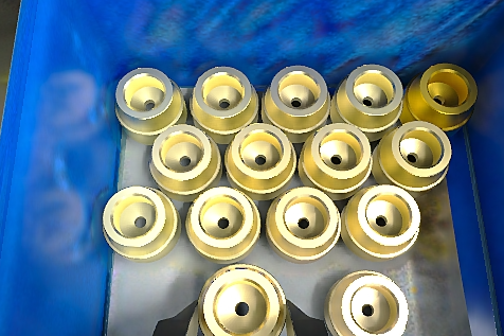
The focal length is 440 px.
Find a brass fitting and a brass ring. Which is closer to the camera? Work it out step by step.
Brass fitting: pixel (334, 138), depth ≈ 24.9 cm
Brass ring: pixel (221, 326), depth ≈ 18.4 cm
Depths: 18.4 < 24.9
Closer: brass ring
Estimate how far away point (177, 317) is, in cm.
17.6
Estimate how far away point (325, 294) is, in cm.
24.2
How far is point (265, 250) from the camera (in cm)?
24.9
